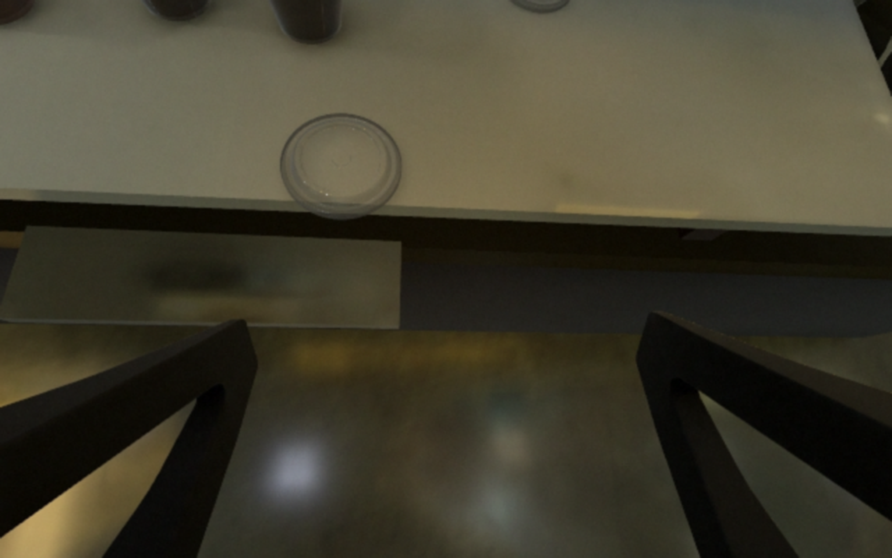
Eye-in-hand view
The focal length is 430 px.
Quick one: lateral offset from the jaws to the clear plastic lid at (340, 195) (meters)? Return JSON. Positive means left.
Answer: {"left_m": 0.078}
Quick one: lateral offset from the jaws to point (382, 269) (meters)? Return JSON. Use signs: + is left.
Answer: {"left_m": 0.065}
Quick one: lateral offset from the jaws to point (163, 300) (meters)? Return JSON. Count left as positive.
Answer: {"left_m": 0.268}
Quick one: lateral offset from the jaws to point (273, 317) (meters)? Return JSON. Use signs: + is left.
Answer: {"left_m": 0.167}
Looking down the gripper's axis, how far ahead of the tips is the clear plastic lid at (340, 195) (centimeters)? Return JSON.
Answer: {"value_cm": 23.0}
